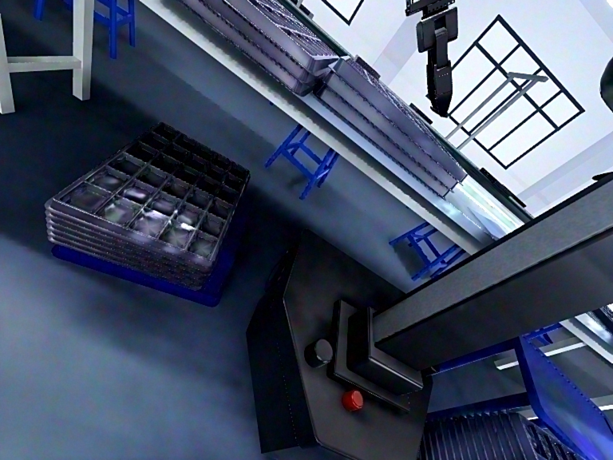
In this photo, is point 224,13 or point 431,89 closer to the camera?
point 224,13

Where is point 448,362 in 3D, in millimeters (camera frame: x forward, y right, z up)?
(1154, 679, -633)

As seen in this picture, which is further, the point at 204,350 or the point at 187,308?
the point at 187,308

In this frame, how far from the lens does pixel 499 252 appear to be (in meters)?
0.43

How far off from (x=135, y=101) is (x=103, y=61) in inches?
13.29

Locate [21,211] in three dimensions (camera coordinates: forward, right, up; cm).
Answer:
(68.7, -81.0, 5.3)

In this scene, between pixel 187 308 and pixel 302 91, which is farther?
pixel 187 308

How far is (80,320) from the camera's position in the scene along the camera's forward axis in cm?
61.3

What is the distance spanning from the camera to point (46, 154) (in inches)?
32.69

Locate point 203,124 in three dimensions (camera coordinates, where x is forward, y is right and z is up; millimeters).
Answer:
(1494, -638, 648)

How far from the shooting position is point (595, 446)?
0.74m

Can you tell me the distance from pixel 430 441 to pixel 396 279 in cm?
103.3

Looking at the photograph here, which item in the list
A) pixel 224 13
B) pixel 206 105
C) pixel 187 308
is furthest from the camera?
pixel 206 105

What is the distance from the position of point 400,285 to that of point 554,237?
1.32 m

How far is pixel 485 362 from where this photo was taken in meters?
1.62

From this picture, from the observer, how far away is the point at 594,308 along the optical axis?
39.7 cm

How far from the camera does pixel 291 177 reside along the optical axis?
171.1 cm

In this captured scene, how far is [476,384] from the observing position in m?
1.41

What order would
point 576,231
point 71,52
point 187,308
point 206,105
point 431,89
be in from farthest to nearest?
point 206,105 > point 71,52 > point 187,308 > point 431,89 > point 576,231

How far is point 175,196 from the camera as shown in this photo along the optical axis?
62.6 centimetres

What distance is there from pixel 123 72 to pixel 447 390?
2.45 metres

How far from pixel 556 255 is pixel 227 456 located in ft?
2.68

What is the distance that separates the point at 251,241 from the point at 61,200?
0.70 meters
